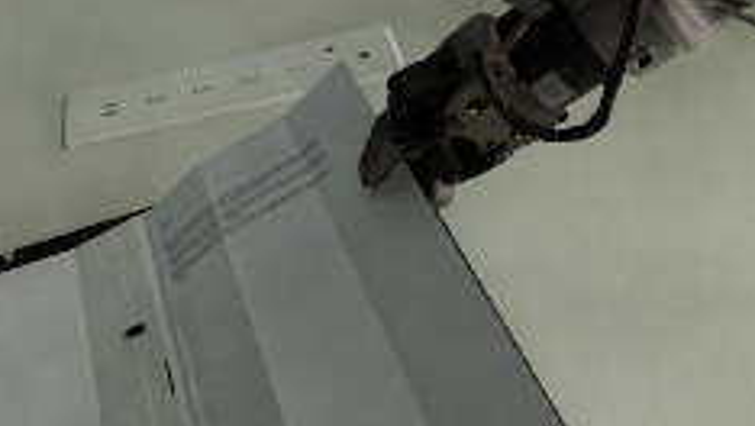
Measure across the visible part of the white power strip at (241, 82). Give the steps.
Real size ≈ 29.8 cm
Opposite edges: (61, 122), (396, 49)
Size in pixels = √((396 − 61)² + (122 − 49)²) = 343 px
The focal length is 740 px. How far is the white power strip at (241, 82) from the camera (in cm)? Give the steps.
Depth = focal length × real size / size in pixels = 740 × 29.8 / 343 = 64.3 cm
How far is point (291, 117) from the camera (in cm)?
51.4
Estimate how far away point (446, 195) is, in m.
0.43
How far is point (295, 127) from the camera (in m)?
0.51
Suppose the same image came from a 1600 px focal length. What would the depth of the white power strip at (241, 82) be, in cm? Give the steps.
Depth = focal length × real size / size in pixels = 1600 × 29.8 / 343 = 139.0 cm
